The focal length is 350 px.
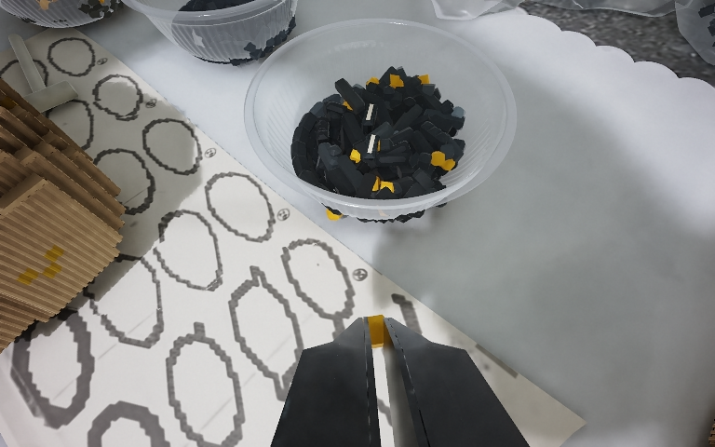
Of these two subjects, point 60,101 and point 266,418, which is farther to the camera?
point 60,101

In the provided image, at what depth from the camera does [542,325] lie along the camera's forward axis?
18.4 centimetres

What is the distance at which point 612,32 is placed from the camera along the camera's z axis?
1.023 feet

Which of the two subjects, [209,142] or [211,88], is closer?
[209,142]

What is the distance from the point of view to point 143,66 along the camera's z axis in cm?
29.1

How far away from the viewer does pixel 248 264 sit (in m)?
0.20

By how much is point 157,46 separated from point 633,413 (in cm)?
41.8

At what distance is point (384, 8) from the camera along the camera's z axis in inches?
13.07

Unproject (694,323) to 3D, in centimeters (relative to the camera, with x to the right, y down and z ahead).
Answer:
(17.9, 5.3, 18.4)

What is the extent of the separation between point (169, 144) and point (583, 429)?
29.4 cm

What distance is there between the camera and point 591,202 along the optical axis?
0.22m

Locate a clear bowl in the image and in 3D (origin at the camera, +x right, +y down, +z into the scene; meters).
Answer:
(255,22), at (-0.074, -0.146, 0.252)

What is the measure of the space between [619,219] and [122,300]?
29.6 cm

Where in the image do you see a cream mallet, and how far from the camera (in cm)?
(58, 94), 25.6 cm

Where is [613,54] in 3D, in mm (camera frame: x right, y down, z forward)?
(219, -144, 296)

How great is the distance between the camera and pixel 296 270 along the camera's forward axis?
197 mm

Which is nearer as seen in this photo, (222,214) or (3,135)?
(3,135)

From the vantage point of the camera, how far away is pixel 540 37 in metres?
0.31

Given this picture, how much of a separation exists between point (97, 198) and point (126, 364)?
8.4cm
